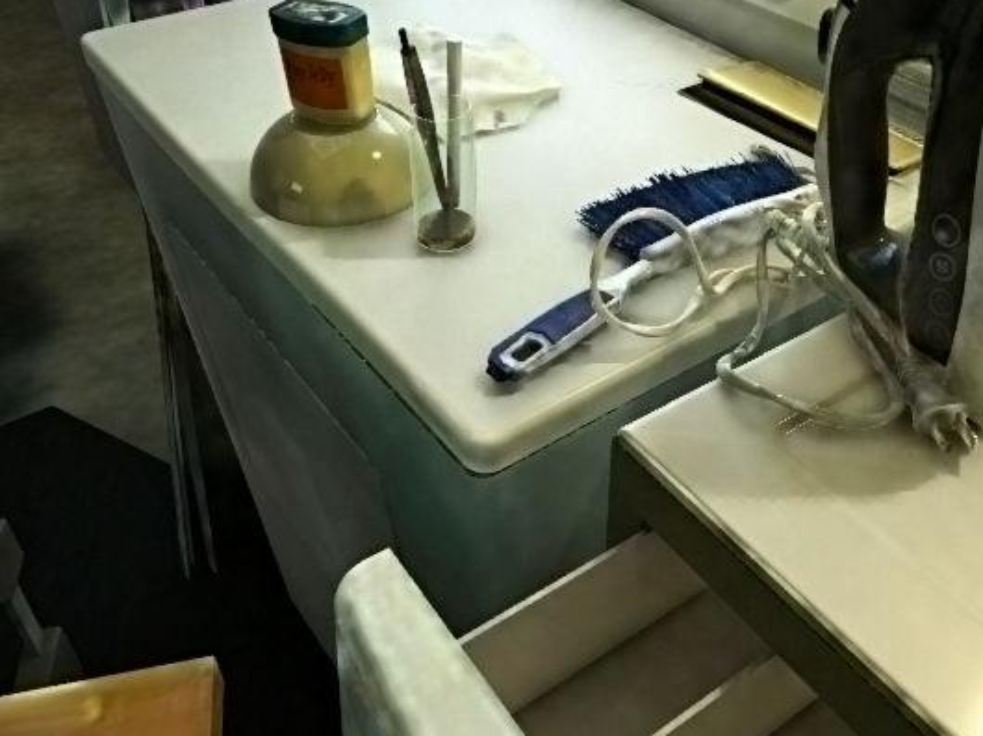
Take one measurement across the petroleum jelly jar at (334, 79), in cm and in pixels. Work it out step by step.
True size ≈ 6.1 cm
Edge pixels: (286, 81), (372, 79)
Size in pixels = √((372 − 286)² + (81 − 79)²) = 86 px
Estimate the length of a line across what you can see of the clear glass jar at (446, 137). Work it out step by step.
True size ≈ 4.2 cm
Edge pixels: (409, 141), (474, 135)
Size in pixels = √((474 − 409)² + (141 − 135)²) = 65 px
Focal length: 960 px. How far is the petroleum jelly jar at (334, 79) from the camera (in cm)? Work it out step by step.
Depth = focal length × true size / size in pixels = 960 × 6.1 / 86 = 68.1 cm
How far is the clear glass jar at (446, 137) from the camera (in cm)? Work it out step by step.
Depth = focal length × true size / size in pixels = 960 × 4.2 / 65 = 62.0 cm
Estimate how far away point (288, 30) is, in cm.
65.8
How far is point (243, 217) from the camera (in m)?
0.718
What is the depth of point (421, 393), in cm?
57.5
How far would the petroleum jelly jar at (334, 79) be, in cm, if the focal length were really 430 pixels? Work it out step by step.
Depth = focal length × true size / size in pixels = 430 × 6.1 / 86 = 30.5 cm
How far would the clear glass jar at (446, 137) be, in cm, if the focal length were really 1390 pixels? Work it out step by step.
Depth = focal length × true size / size in pixels = 1390 × 4.2 / 65 = 89.8 cm
